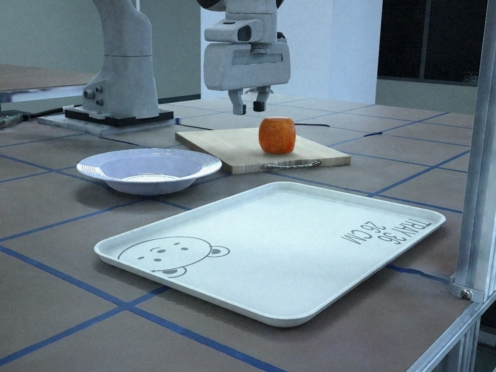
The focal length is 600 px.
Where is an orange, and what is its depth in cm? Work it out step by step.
Location: (271, 132)
Edge pixels: (277, 116), (277, 154)
Apparent size = 154 - 116 = 38 px
Actual size ~ 6.8 cm
Distance from the camera = focal length * actual size / apparent size = 600 * 6.8 / 38 = 107.4 cm
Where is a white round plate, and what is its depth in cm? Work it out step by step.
Location: (161, 178)
Edge pixels: (79, 171), (215, 171)
Apparent size = 215 - 79 = 136 px
Actual size ~ 19.8 cm
Distance from the camera = focal length * actual size / apparent size = 600 * 19.8 / 136 = 87.4 cm
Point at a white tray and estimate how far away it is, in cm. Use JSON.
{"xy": [322, 233], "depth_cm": 73.2}
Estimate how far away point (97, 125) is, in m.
1.36
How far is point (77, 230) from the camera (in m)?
0.73
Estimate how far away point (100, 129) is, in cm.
132.4
